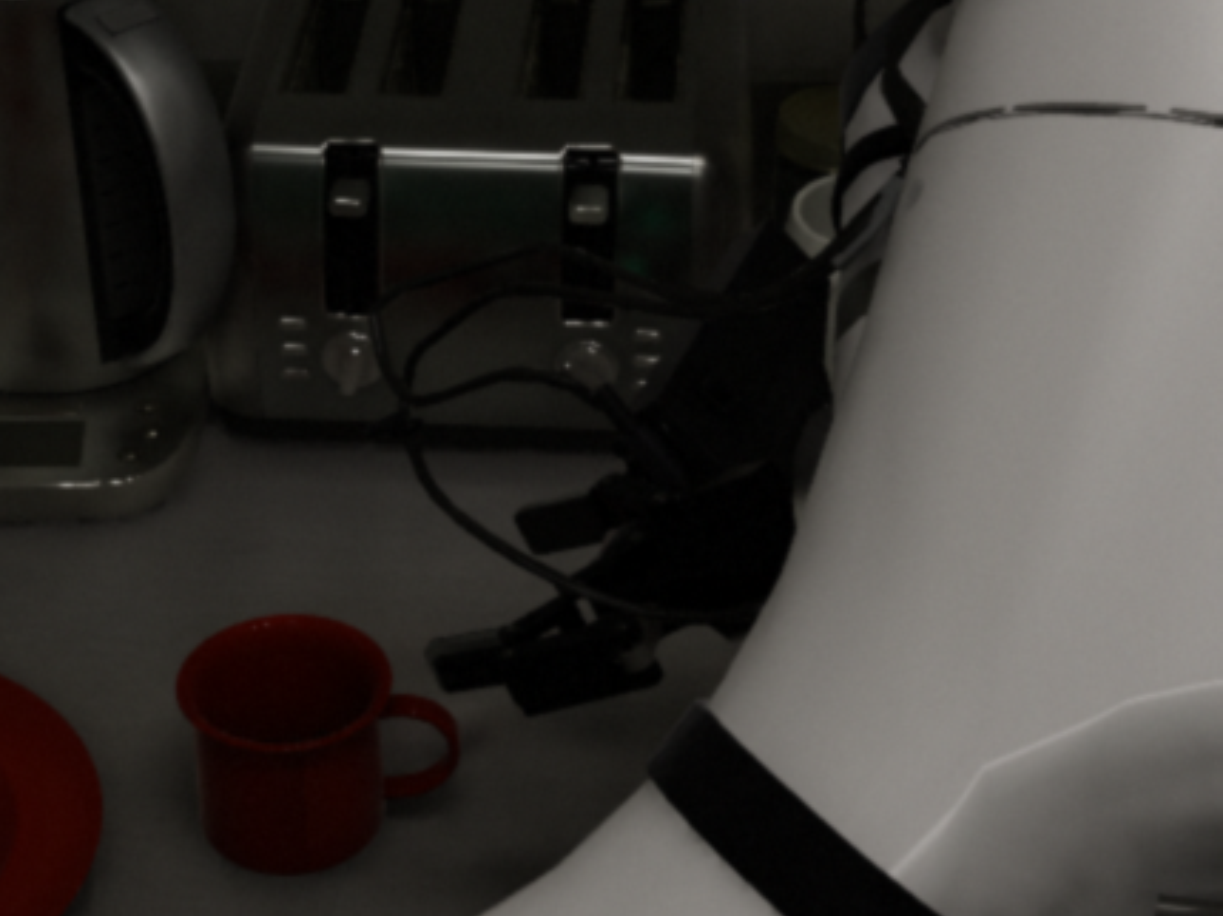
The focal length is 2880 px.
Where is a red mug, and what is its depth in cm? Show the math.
Position in the image: (308, 809)
Opposite edges: (210, 634), (375, 833)
Size in pixels = sqrt((375 - 210)^2 + (833 - 634)^2) = 259 px
Physical size: about 11.0 cm
Depth = focal length * physical size / size in pixels = 2880 * 11.0 / 259 = 122.3 cm
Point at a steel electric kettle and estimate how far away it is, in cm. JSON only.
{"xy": [7, 109], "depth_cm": 140.8}
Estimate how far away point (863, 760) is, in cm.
40.0
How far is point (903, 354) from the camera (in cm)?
42.8
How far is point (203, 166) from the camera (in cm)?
138.9
